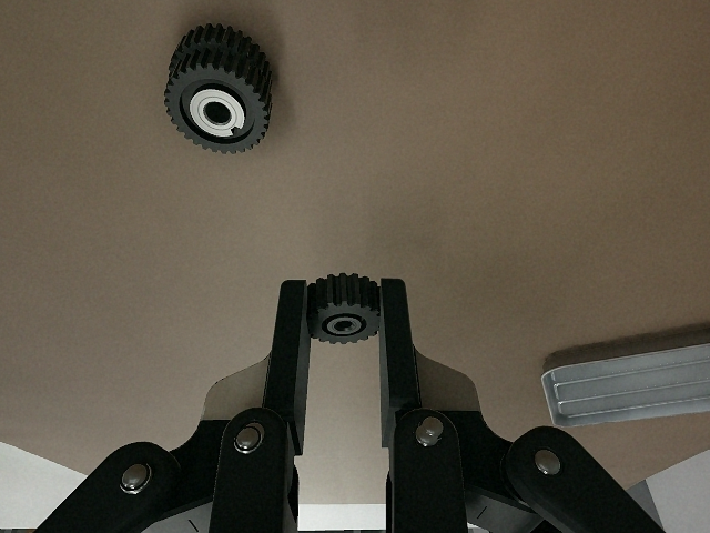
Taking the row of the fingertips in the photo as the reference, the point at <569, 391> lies below it.
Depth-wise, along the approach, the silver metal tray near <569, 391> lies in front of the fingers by 11.9 cm.
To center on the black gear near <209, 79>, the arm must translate left.
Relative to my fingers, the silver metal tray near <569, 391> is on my right.
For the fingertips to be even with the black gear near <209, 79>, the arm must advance 5.6 cm.
